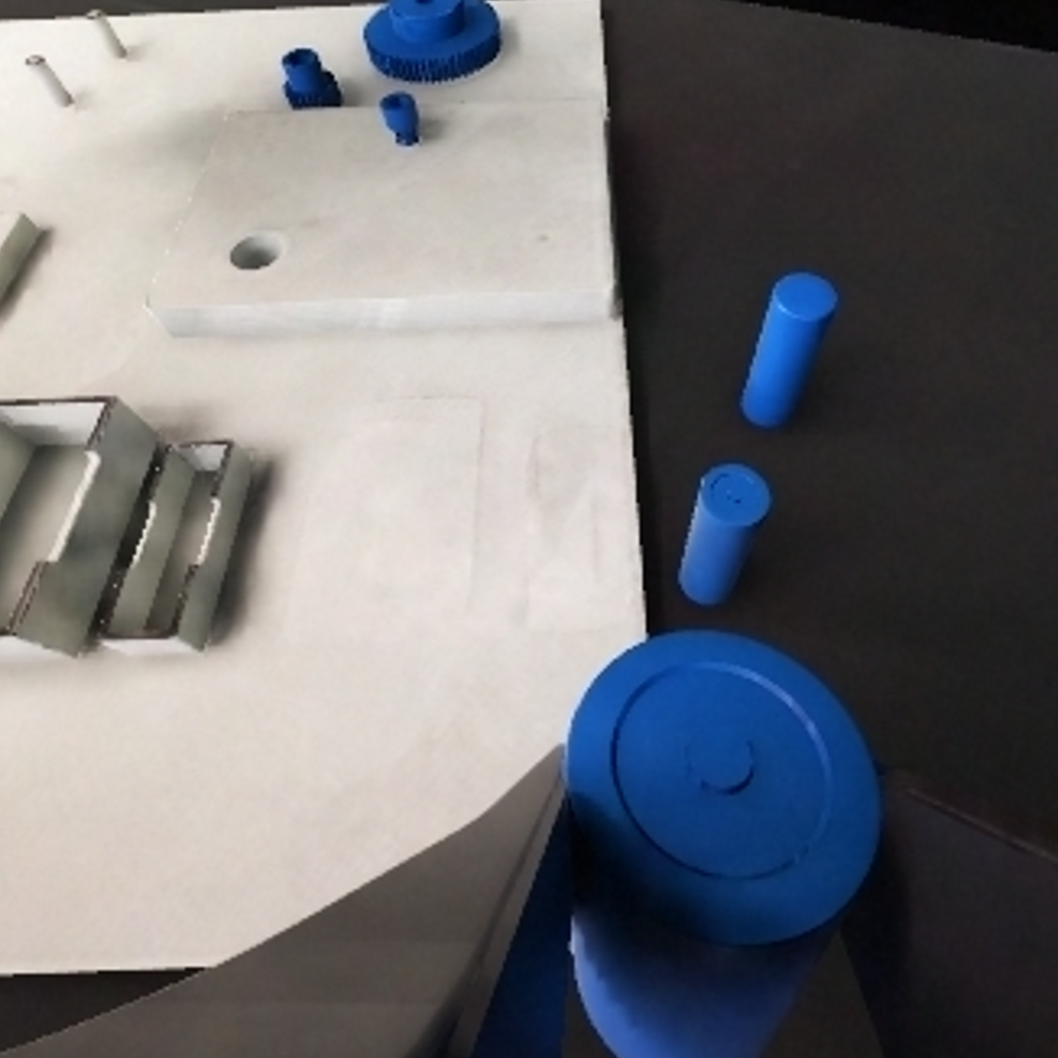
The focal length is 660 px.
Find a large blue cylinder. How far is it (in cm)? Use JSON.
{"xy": [728, 816], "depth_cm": 6.7}
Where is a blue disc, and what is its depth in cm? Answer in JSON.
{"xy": [433, 14], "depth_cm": 28.7}
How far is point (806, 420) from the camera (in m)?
0.205
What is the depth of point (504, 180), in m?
0.238
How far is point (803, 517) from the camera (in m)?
0.188
